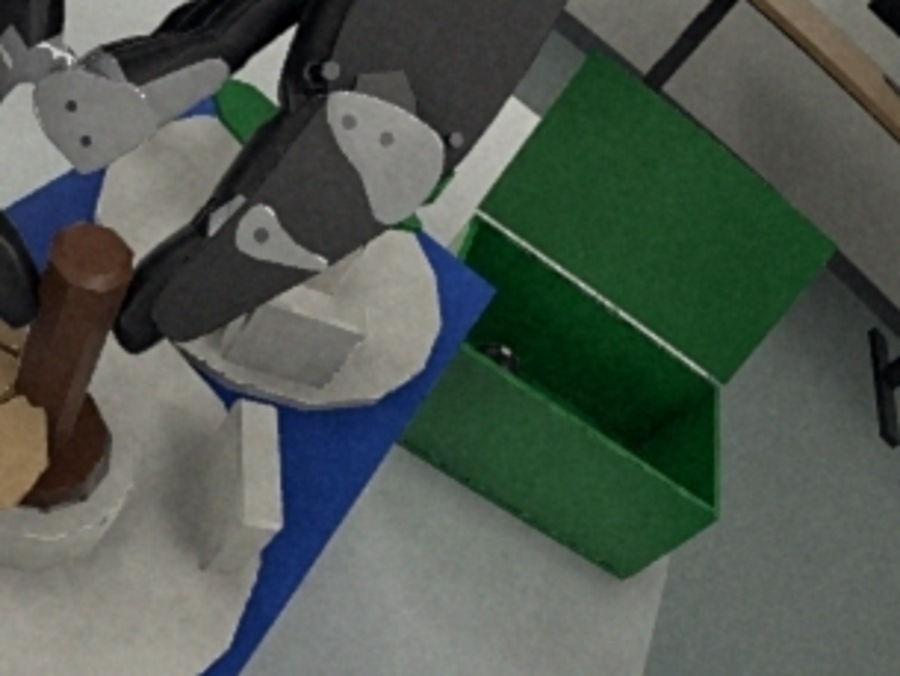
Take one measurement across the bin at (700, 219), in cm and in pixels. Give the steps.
Actual span ~ 20.7 cm
Edges: (504, 510), (725, 151)
Apparent span = sqrt((725 - 504)**2 + (510 - 151)**2) = 422 px
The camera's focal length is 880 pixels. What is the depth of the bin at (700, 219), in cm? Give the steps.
Depth = focal length * actual span / apparent span = 880 * 20.7 / 422 = 43.2 cm
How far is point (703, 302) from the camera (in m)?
0.443
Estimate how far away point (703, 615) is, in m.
1.583
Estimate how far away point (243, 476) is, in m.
0.159
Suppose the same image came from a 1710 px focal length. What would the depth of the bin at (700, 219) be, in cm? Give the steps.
Depth = focal length * actual span / apparent span = 1710 * 20.7 / 422 = 83.9 cm
